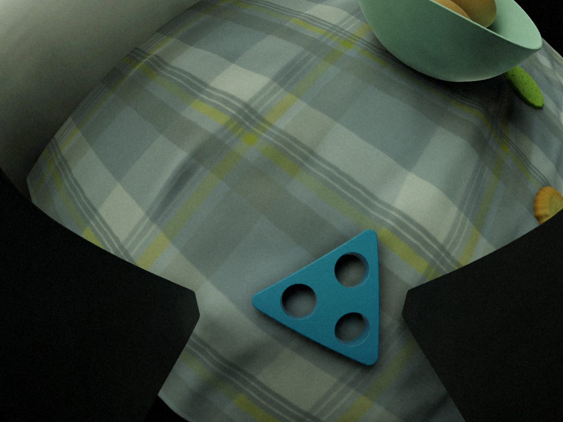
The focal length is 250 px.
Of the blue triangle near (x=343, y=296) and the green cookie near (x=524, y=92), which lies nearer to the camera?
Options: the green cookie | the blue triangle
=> the blue triangle
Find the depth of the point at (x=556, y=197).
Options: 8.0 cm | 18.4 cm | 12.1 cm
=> 8.0 cm
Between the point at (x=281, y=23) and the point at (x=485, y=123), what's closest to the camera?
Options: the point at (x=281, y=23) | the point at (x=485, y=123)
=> the point at (x=485, y=123)
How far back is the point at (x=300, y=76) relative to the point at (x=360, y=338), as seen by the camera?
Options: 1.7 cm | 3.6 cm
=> 3.6 cm
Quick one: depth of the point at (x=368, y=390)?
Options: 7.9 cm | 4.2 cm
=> 7.9 cm
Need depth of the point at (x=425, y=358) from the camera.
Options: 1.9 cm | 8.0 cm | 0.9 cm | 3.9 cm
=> 8.0 cm
